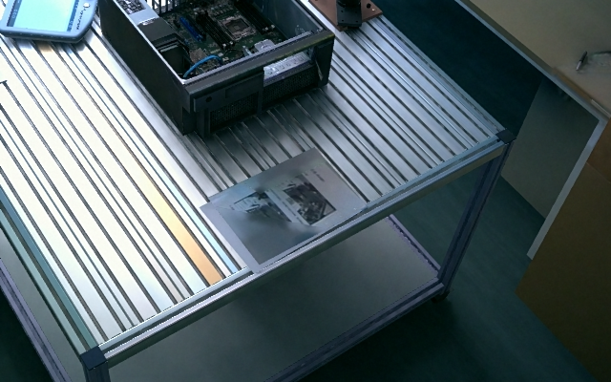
i need the depth for the printed page at (209, 207) Answer: 1.91 meters
What's the distance from my viewpoint to the spot at pixel (102, 290)? Answer: 1.75 meters
What's the depth of the printed paper sheet at (268, 222) in this frame? Answer: 1.90 meters
How far from the camera would you say the spot at pixel (444, 321) is? Answer: 2.76 meters
Looking at this photo, what's the depth of the spot at pixel (17, 144)? Answer: 1.97 meters
